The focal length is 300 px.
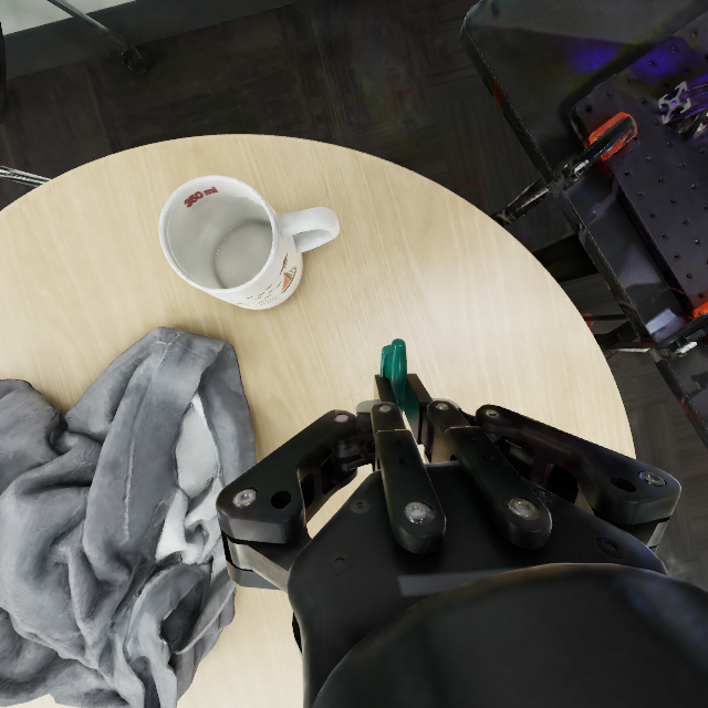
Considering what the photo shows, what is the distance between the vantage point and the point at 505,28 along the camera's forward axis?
31.1 centimetres

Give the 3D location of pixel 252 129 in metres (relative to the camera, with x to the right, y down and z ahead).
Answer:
(-0.346, -0.765, 1.040)

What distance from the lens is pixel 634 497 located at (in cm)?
8.0

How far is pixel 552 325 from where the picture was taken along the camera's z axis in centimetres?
34.6

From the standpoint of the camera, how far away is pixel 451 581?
0.206ft

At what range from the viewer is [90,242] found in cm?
32.6

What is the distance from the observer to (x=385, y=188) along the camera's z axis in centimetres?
33.0

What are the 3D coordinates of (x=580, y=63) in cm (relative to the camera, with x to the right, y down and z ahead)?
(23.4, -30.1, 31.5)

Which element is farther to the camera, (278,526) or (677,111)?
(677,111)

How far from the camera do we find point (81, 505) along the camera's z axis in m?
0.282

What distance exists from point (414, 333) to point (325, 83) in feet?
3.748

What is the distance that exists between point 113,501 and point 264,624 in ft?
0.767

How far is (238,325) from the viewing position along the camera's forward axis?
1.105 feet

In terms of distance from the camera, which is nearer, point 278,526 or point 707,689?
point 707,689

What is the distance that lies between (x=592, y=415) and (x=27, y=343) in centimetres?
64.1

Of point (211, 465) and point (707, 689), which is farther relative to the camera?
point (211, 465)

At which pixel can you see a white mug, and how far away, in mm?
(210, 217), 283 mm

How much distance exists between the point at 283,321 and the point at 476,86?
48.42 inches
